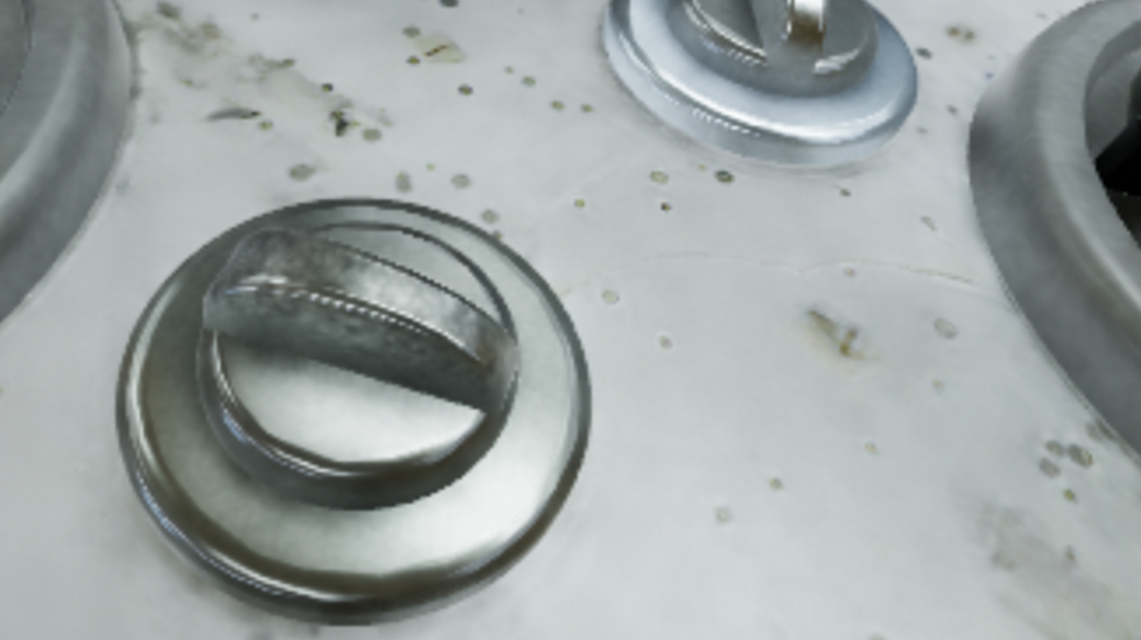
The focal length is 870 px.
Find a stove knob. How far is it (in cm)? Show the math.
Pixel: (313, 368)
Opposite edges: (196, 365), (521, 365)
Size in pixels = 521 - 196 = 325 px
Physical size ~ 3.4 cm
Distance from the camera = focal length * physical size / size in pixels = 870 * 3.4 / 325 = 9.1 cm
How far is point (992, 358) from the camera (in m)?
0.117
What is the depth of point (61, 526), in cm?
8.9
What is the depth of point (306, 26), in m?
0.145
